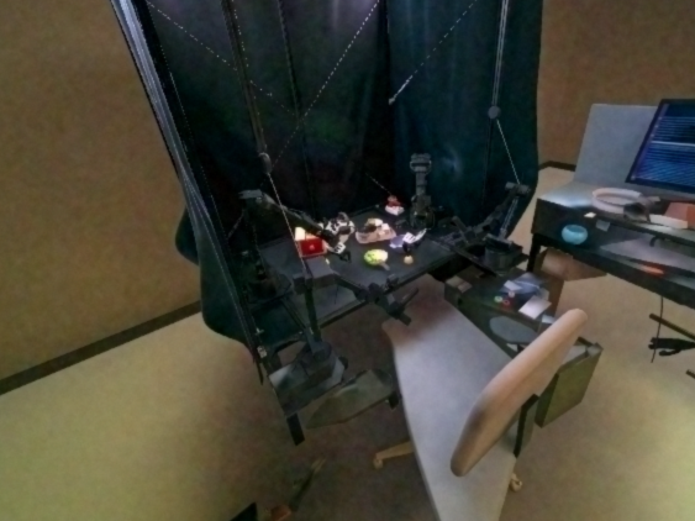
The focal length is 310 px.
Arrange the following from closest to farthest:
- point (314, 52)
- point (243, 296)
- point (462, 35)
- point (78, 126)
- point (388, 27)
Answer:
1. point (243, 296)
2. point (462, 35)
3. point (314, 52)
4. point (388, 27)
5. point (78, 126)

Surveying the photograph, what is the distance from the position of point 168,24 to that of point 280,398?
57.17 inches

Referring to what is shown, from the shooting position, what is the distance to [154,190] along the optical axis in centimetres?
208.8

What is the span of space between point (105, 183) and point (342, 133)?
1457mm

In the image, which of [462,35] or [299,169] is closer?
[462,35]

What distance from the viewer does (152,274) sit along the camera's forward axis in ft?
7.604

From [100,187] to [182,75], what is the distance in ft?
3.505

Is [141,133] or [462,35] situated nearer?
[462,35]

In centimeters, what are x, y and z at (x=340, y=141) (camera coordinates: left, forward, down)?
(4.0, 177.7, -70.9)

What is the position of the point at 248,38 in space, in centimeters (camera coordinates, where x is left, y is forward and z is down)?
(44.4, 134.4, -100.2)

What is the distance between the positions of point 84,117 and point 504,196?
2296 mm

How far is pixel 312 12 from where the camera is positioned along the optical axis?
1.417m

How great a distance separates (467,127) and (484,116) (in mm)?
102

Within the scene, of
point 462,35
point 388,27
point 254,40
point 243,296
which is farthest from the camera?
point 388,27

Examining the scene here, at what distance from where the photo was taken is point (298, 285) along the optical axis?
2.752ft

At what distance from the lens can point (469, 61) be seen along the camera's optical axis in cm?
127.5

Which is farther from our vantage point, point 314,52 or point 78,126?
point 78,126

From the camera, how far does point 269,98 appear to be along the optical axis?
4.880 feet

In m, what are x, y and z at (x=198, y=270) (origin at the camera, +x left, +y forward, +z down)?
(1.127, 2.472, 0.067)

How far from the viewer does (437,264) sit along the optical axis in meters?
1.497

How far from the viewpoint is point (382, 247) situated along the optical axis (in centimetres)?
167.1

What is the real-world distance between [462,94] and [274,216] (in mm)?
1178

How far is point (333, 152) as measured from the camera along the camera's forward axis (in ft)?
5.866
